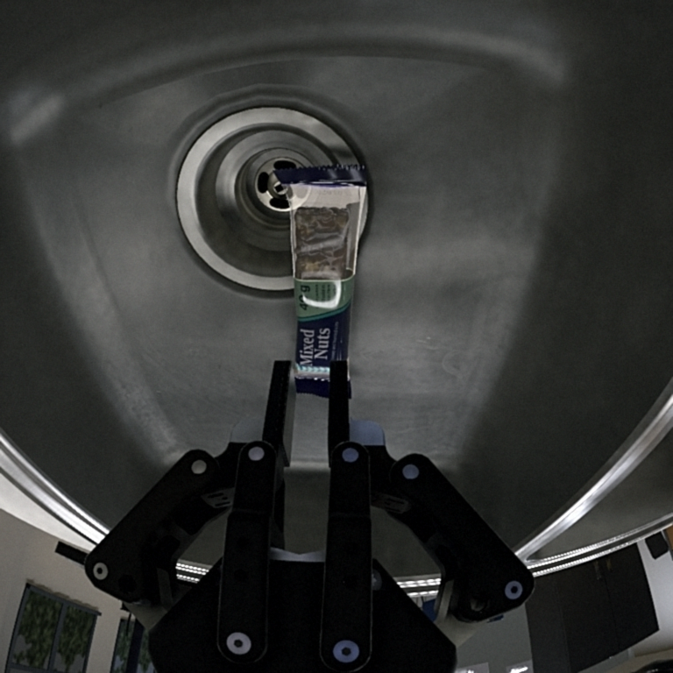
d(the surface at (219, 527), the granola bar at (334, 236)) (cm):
30.2
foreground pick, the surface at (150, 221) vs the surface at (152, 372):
surface at (150, 221)
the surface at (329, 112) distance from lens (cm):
14.4
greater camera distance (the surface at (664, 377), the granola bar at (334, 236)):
granola bar at (334, 236)
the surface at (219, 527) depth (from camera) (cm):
29.7
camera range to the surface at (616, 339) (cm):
12.5
